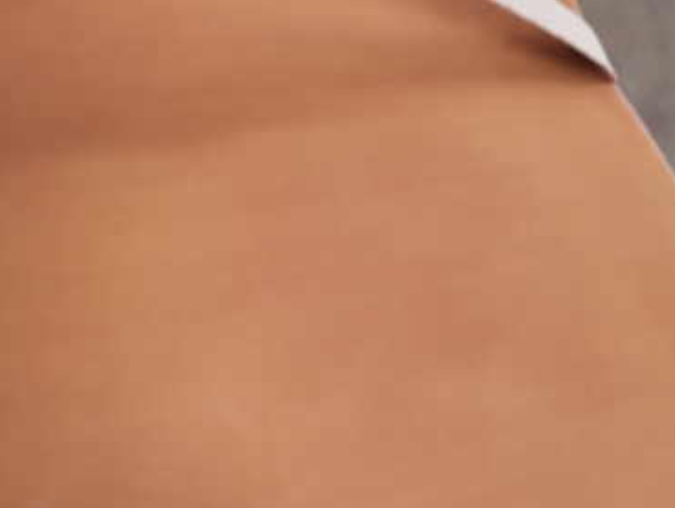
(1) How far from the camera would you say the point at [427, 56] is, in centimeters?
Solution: Estimated at 19.6cm.
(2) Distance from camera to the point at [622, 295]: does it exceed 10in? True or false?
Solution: false
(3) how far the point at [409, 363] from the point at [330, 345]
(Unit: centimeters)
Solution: That's roughly 1.2cm.
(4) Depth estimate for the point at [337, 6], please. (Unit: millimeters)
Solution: 192mm or so.
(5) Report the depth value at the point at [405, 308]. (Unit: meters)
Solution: Close to 0.161m.
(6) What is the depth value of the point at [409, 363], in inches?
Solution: Roughly 6.2in from the viewpoint.
